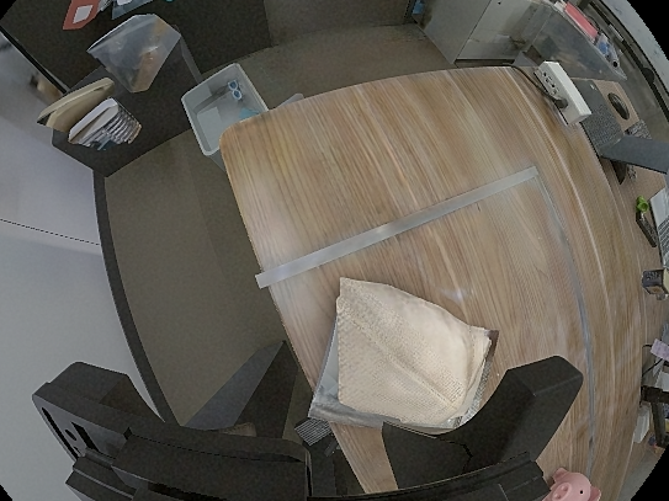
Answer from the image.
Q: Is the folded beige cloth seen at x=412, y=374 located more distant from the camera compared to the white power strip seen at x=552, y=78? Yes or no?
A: no
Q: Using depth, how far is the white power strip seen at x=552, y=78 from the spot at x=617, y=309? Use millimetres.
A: 498
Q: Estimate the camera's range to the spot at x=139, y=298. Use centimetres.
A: 110.0
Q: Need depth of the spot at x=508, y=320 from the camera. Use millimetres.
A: 323
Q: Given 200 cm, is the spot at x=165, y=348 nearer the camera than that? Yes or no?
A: yes
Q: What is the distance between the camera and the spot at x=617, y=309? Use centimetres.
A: 34.3
